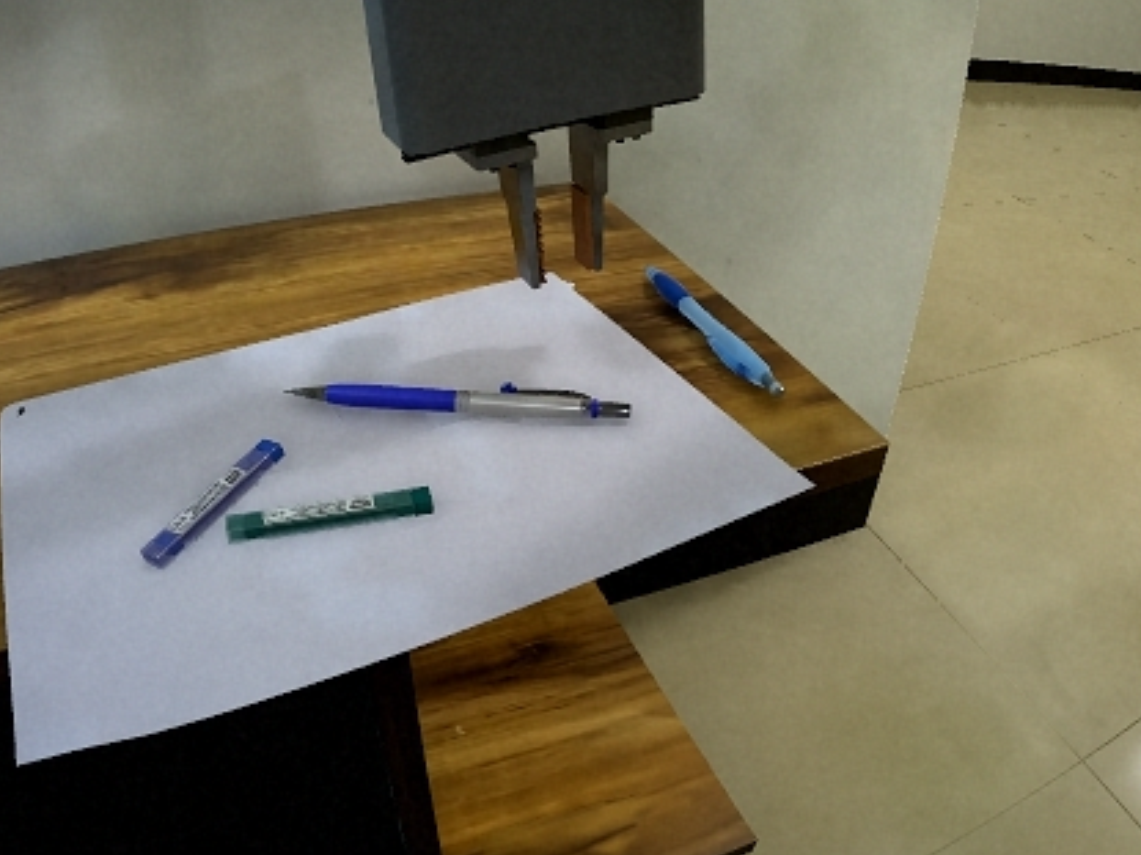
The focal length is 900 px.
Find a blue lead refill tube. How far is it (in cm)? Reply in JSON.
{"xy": [196, 526], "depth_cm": 30.0}
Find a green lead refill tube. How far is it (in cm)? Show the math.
Position in the image: (237, 523)
Endpoints: (225, 530), (412, 502)
Size in the image = sqrt((412 - 225)**2 + (530 - 502)**2) = 189 px
Physical size ~ 6.8 cm
Distance = focal length * physical size / size in the image = 900 * 6.8 / 189 = 32.4 cm
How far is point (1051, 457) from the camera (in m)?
1.124
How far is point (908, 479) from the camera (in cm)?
107.7
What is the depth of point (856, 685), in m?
0.798
